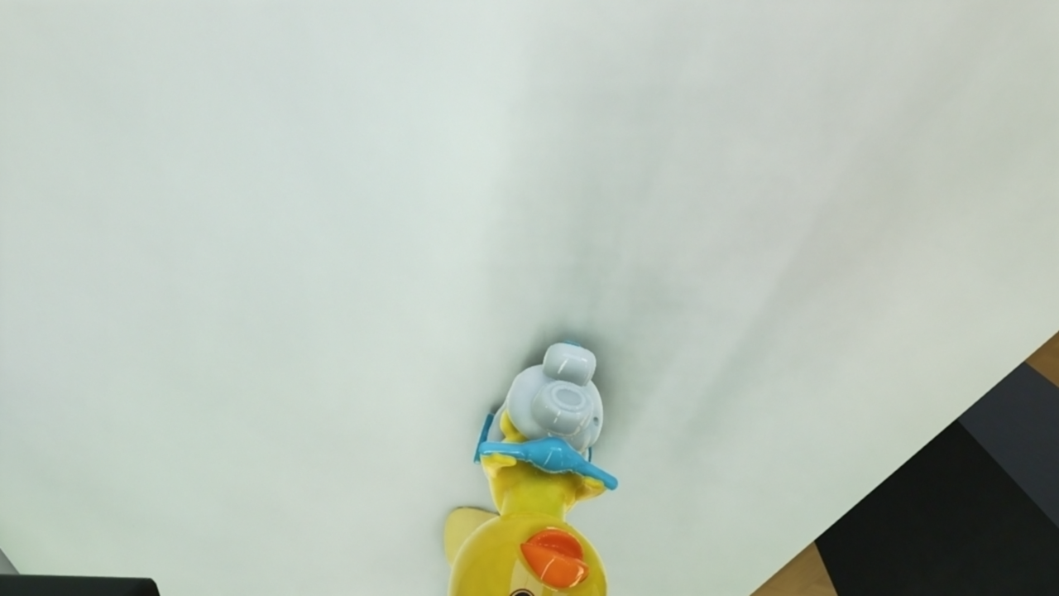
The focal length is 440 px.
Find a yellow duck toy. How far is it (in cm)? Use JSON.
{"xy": [535, 536], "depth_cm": 13.6}
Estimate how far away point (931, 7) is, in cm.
12.3
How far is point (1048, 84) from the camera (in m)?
0.128
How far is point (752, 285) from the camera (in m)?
0.173
